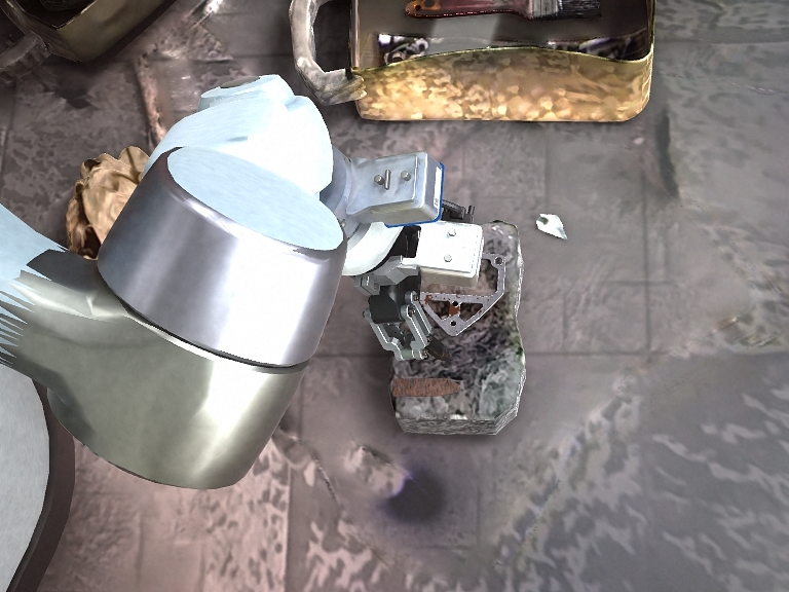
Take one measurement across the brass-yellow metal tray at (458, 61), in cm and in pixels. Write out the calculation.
Physical size ≈ 31.0 cm
Edge pixels: (293, 60), (652, 60)
Size in the image = 652 - 293 = 359 px
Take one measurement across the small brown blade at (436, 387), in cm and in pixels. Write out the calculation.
Physical size ≈ 5.4 cm
Edge pixels: (393, 387), (460, 387)
Size in the image = 460 - 393 = 67 px
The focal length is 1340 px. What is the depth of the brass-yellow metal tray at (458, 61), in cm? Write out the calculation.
Distance from the camera = focal length * physical size / size in the image = 1340 * 31.0 / 359 = 115.7 cm
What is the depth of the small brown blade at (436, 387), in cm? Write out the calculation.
Distance from the camera = focal length * physical size / size in the image = 1340 * 5.4 / 67 = 108.0 cm
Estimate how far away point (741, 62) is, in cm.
122.1
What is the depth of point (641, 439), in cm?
112.1
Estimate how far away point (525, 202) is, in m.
1.20
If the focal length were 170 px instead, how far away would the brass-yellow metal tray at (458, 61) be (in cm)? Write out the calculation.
Distance from the camera = focal length * physical size / size in the image = 170 * 31.0 / 359 = 14.7 cm
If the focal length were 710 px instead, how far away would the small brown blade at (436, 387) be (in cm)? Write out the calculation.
Distance from the camera = focal length * physical size / size in the image = 710 * 5.4 / 67 = 57.2 cm
